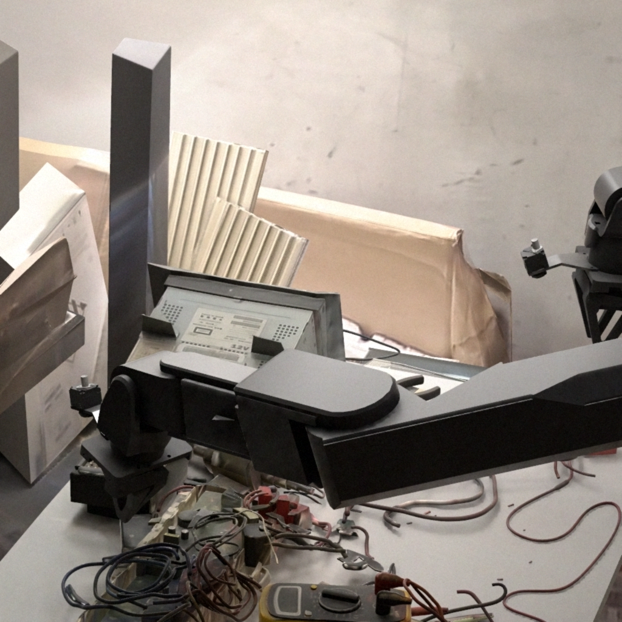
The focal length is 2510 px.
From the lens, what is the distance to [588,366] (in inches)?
89.25

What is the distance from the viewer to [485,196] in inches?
145.38

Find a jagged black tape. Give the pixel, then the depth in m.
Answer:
(350, 565), 2.608 m

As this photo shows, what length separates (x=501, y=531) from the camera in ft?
8.98

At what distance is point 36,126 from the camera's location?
13.180 ft

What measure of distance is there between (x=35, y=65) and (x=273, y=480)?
1.40 meters

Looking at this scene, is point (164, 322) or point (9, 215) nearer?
point (164, 322)

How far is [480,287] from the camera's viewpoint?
3680mm

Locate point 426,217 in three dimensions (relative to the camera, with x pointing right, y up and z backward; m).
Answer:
(0.173, 0.140, -3.752)

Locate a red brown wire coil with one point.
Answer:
[206,576]

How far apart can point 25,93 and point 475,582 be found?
1.63 meters

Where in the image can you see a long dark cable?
[424,502]

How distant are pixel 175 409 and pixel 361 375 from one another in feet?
0.81

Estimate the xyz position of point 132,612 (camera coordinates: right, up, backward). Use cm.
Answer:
(-17.5, -29.5, -245.3)

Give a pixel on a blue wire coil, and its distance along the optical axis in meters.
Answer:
(169, 613), 2.409 meters

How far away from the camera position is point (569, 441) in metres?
2.27

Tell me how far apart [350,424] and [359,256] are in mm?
1466

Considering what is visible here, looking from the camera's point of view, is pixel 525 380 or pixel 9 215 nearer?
pixel 525 380

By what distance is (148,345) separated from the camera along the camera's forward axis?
9.419 ft

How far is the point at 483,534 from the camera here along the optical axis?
2.73 meters

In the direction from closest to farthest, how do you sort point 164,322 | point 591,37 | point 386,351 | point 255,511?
1. point 255,511
2. point 164,322
3. point 386,351
4. point 591,37
